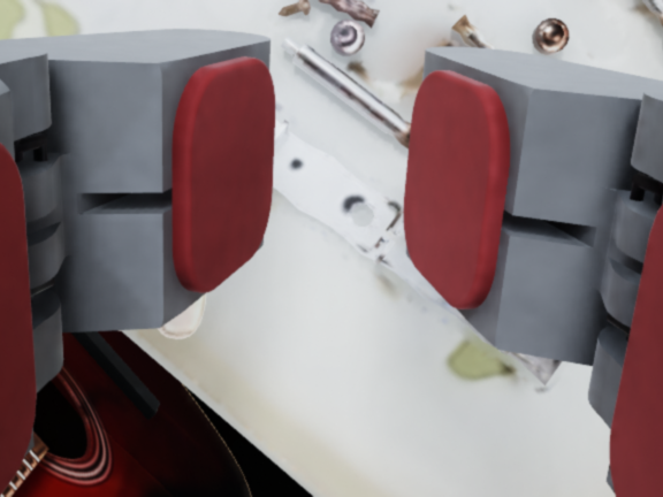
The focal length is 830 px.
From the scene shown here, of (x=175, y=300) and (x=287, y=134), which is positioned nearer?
(x=175, y=300)

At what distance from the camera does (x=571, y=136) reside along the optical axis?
0.321 feet

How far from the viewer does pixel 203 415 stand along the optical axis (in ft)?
2.46

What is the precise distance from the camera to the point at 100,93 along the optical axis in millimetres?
97

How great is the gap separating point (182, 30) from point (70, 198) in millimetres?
46

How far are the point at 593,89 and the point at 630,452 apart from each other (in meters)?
0.05

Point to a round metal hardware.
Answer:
(556,32)

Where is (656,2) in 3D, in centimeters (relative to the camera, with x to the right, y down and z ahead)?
(7.1, -5.3, 18.0)

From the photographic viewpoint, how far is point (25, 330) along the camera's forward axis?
0.07 metres

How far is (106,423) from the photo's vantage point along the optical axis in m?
0.54

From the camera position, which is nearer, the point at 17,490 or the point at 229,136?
the point at 229,136

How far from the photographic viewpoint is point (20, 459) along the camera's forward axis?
0.07 m

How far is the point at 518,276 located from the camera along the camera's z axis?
105 millimetres

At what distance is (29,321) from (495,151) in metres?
0.06

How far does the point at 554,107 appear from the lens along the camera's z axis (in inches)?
3.84

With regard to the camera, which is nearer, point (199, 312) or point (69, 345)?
point (199, 312)

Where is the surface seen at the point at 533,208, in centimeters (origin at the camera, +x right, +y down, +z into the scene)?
(2.5, -0.5, 10.2)

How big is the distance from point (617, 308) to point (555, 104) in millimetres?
25
